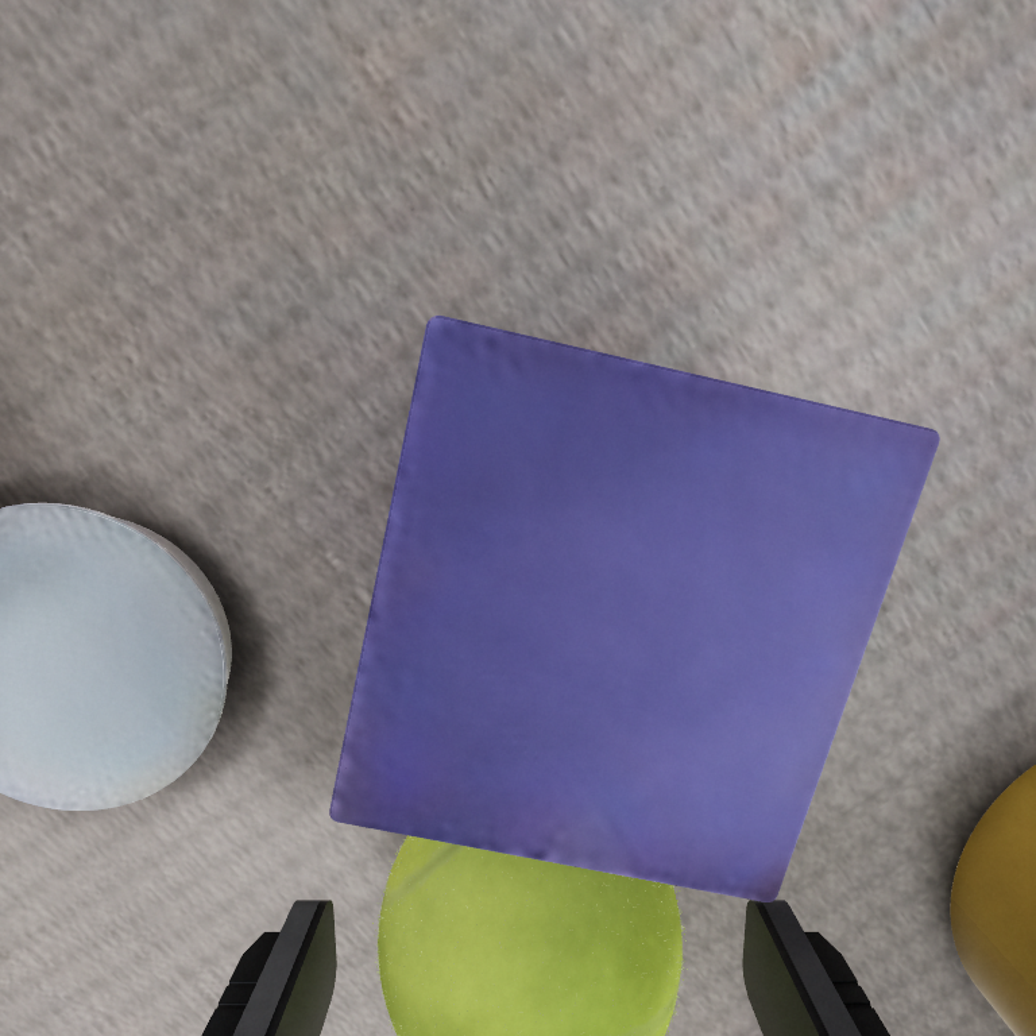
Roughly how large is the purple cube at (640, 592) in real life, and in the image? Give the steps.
Real size: about 7.3 cm
Endpoints: (585, 868), (685, 370)
Apparent size = sqrt((685 - 585)^2 + (868 - 370)^2) = 508 px
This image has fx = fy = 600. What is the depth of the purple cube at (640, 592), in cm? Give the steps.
Depth = focal length * real size / apparent size = 600 * 7.3 / 508 = 8.6 cm
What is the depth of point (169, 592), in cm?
14.0
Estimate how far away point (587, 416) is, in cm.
7.6
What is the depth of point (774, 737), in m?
0.086
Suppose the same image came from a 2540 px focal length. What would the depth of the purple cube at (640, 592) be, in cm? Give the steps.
Depth = focal length * real size / apparent size = 2540 * 7.3 / 508 = 36.5 cm
